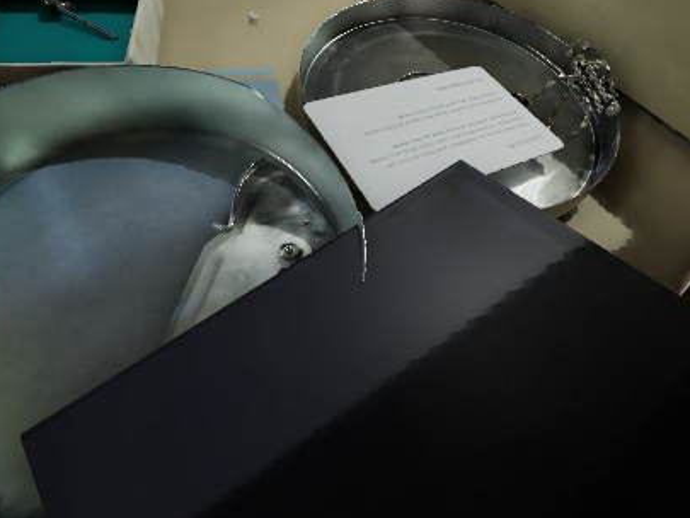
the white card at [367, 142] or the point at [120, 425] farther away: The white card at [367, 142]
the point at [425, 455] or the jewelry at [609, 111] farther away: The jewelry at [609, 111]
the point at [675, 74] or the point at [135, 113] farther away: The point at [675, 74]
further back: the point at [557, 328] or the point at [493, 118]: The point at [493, 118]
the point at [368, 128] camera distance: 0.125 m
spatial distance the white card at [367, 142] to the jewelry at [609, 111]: 0.098 m
